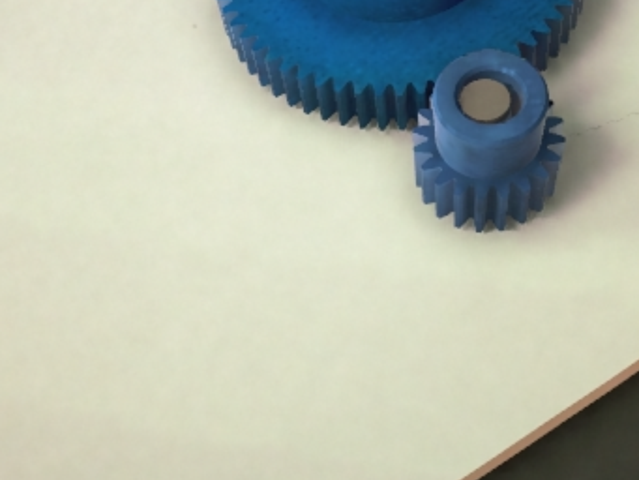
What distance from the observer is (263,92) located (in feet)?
0.619

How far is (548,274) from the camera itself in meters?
0.168

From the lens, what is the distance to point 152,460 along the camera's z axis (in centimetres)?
16.1

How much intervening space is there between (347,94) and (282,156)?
15 millimetres

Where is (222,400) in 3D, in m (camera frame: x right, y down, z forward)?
(-0.014, 0.023, 0.164)

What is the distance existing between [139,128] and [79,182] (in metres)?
0.014

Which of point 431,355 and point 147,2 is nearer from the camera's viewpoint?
point 431,355

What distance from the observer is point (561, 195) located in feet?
0.570

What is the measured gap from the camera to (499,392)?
160 millimetres

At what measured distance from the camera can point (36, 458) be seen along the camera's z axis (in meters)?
0.162

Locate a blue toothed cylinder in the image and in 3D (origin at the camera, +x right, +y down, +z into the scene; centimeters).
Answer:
(501, 156), at (2.5, -1.2, 15.9)

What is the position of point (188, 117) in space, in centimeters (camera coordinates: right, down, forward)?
(-2.2, -2.0, 18.8)

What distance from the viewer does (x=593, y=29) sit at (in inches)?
7.39

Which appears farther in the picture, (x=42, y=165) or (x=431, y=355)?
(x=42, y=165)

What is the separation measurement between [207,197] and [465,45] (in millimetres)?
47

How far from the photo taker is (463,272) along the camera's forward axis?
6.67 inches

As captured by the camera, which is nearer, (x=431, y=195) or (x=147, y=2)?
(x=431, y=195)

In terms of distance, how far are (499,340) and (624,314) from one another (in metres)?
0.018
